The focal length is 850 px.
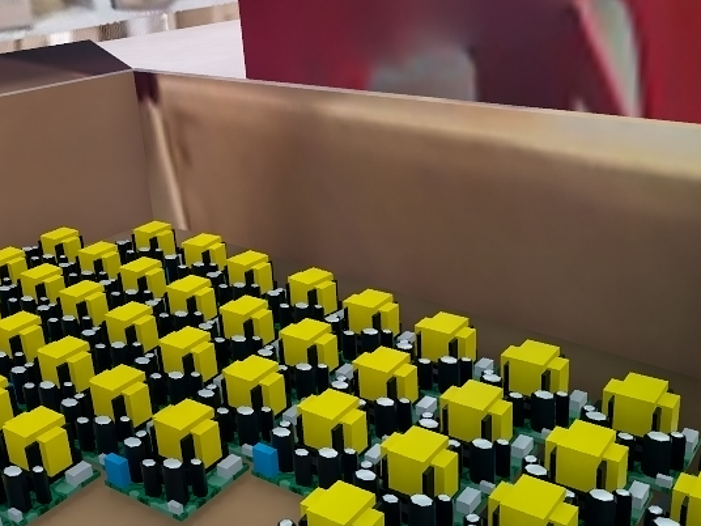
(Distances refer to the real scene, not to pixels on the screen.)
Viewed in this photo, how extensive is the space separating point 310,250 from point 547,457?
0.631 feet

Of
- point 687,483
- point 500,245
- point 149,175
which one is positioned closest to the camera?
point 687,483

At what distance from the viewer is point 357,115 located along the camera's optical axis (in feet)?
1.168

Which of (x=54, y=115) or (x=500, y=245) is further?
(x=54, y=115)

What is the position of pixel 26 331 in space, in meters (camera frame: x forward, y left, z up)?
(0.309, 0.119, -0.025)

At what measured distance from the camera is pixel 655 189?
28.2 cm

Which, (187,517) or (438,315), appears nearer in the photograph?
(187,517)

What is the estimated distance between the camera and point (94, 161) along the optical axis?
1.451 ft

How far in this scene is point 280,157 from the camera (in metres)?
0.395

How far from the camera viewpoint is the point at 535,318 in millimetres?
330

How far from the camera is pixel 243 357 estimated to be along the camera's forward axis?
30.2 centimetres

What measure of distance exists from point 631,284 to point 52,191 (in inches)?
11.13

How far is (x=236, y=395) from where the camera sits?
27.0cm

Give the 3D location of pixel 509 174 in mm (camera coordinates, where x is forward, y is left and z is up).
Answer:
(317, -59, 33)

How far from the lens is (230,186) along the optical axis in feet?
1.395

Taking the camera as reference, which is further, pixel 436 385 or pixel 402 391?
pixel 436 385

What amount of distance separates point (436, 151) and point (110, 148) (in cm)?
19.7

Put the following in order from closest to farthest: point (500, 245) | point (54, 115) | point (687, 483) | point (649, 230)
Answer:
point (687, 483) < point (649, 230) < point (500, 245) < point (54, 115)

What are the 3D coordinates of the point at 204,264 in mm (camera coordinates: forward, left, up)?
(369, 64, -1)

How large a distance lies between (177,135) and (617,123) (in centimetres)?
23.9

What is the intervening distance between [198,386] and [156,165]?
210 mm

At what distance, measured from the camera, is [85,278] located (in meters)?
0.365

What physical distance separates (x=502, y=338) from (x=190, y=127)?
0.200 m
